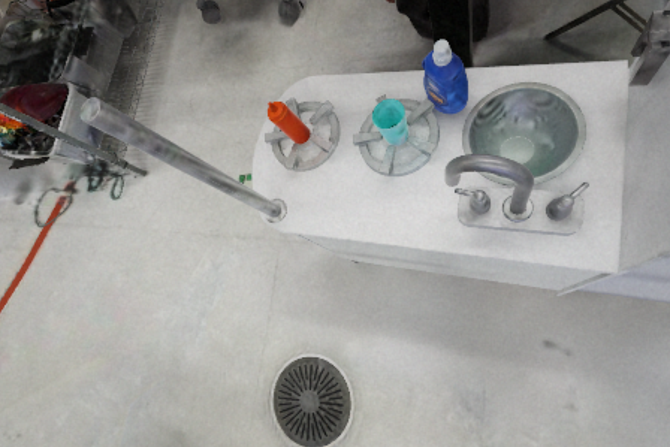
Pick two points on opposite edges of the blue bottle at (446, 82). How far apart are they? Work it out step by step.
Real size: about 6.3 cm
Opposite edges: (423, 82), (468, 82)
Size in the image = 468 - 423 = 45 px
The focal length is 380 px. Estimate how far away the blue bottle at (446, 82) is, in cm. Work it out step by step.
Depth = focal length * real size / size in the image = 380 * 6.3 / 45 = 53.2 cm
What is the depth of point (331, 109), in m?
0.66
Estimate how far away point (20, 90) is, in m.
1.29
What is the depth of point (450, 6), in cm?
77.3
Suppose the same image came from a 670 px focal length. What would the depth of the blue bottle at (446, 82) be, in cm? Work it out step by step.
Depth = focal length * real size / size in the image = 670 * 6.3 / 45 = 93.8 cm
